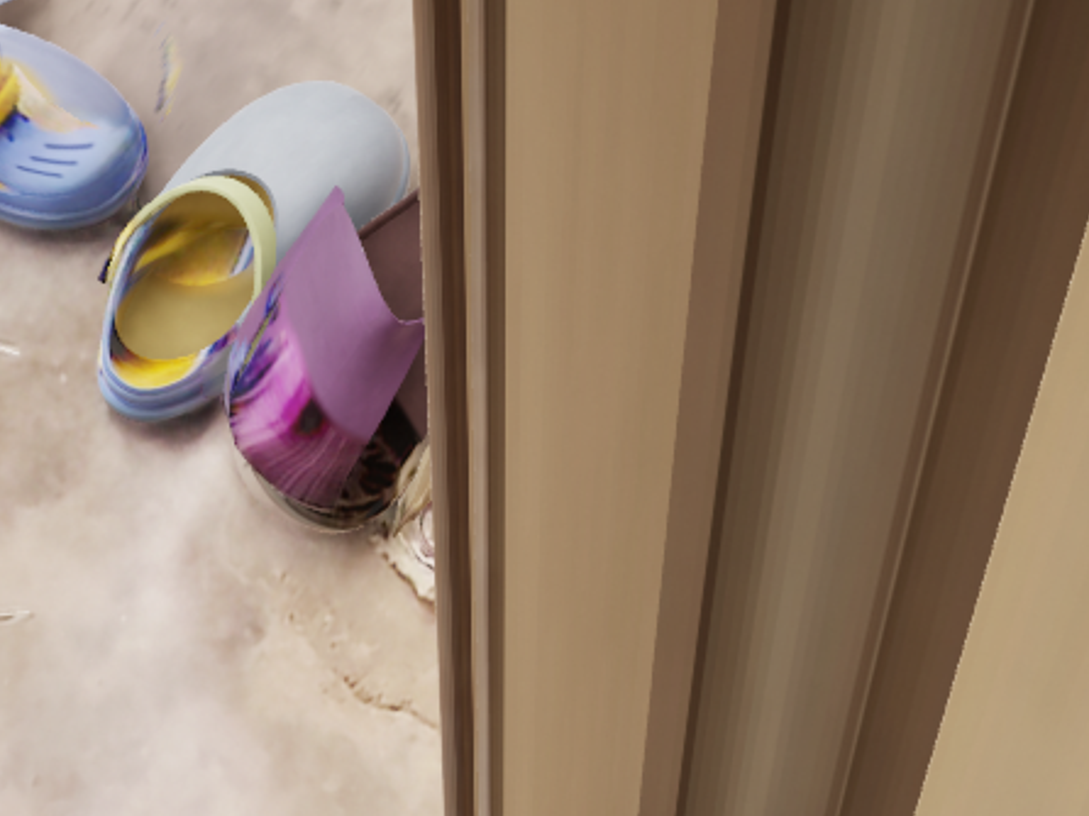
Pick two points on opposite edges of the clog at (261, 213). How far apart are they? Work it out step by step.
Physical size ≈ 25.1 cm
Opposite edges: (100, 389), (370, 97)
Size in pixels = √((370 − 100)² + (389 − 97)²) = 398 px
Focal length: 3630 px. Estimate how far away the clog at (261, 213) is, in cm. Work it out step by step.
Depth = focal length × physical size / size in pixels = 3630 × 25.1 / 398 = 228.9 cm
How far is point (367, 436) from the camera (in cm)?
217.5
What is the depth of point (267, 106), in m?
2.250
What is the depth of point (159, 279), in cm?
227.0
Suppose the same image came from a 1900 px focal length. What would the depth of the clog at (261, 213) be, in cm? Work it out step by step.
Depth = focal length × physical size / size in pixels = 1900 × 25.1 / 398 = 119.8 cm
